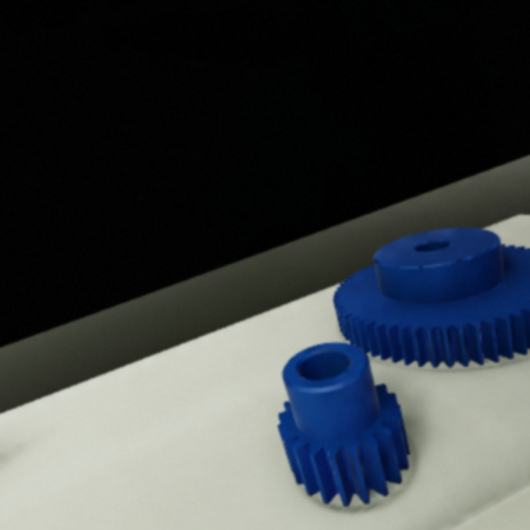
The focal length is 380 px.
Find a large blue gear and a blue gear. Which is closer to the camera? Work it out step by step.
Large blue gear: pixel (498, 290), depth ≈ 9.5 cm
Blue gear: pixel (338, 407), depth ≈ 6.0 cm
Comparison: 6.0 < 9.5
Closer to the camera: blue gear
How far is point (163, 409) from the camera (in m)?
0.106
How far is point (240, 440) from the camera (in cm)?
8.5
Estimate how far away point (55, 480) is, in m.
0.090
